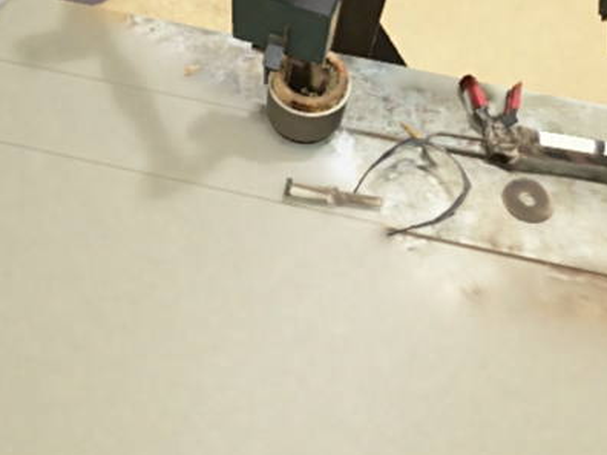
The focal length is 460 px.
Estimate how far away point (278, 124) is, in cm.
81.2
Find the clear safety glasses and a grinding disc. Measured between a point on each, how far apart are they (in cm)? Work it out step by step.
Clear safety glasses: pixel (440, 163), depth ≈ 80.6 cm
Grinding disc: pixel (543, 206), depth ≈ 80.8 cm
Difference across the image ≈ 19.4 cm
Depth difference = 80.8 - 80.6 = 0.2 cm
Straight-line distance = √(difference across the image² + depth difference²) = √(19.4² + 0.2²) = 19.4 cm
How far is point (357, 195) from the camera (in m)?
0.784
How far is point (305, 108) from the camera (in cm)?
75.5
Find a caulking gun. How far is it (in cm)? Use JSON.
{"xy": [502, 138], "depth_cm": 81.5}
